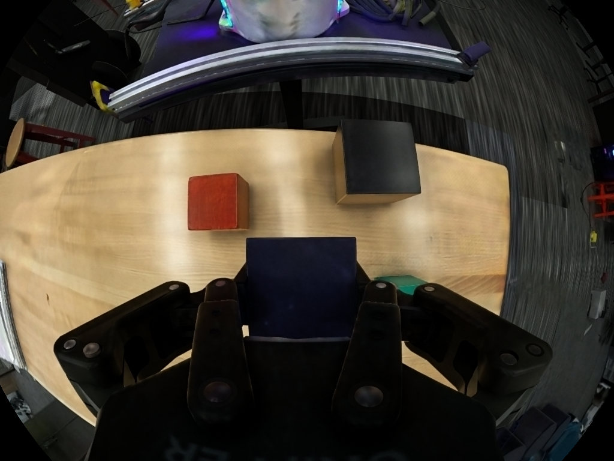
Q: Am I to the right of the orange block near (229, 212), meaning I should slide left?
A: yes
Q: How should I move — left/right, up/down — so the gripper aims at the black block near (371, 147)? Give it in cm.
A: right by 5.6, up by 8.2
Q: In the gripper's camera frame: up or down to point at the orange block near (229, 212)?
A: up
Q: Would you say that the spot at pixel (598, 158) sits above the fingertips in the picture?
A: yes
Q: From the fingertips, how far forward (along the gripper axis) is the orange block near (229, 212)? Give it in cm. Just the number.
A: 7.2
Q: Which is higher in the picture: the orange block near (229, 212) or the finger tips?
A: the orange block near (229, 212)
